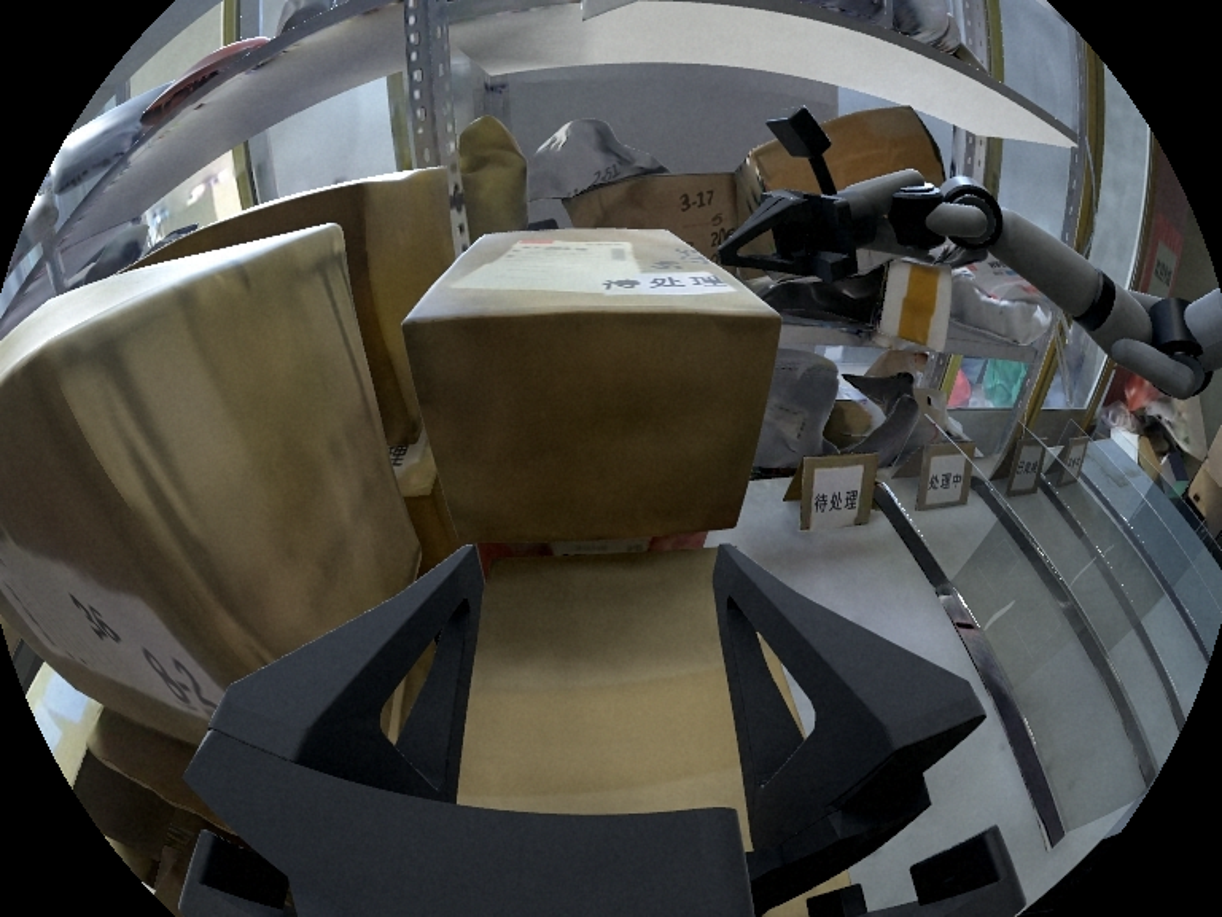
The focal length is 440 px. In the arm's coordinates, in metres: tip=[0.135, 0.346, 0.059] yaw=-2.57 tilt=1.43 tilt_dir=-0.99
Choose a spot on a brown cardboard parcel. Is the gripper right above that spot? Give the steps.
Brown cardboard parcel: pixel (567, 366)
Spot straight below the gripper: (611, 682)
Offset right in the picture ≈ -0.010 m
Offset up in the picture ≈ 0.064 m
Picture right, in the arm's axes = (cos(yaw), sin(yaw)) = (cos(-2.57), sin(-2.57)) = (-0.841, -0.541)
Picture up, in the arm's axes = (-sin(yaw), cos(yaw)) = (0.541, -0.841)
Move = offset right × picture right + offset up × picture up = -0.010 × (-0.841, -0.541) + 0.064 × (0.541, -0.841) = (0.043, -0.048) m
Target = tip + move = (0.135, 0.346) + (0.043, -0.048) = (0.178, 0.298) m
Length of the move = √(0.043² + (-0.048)²) = 0.064 m
Lined up (within 0.02 m)? 0.064 ≥ 0.02, so no
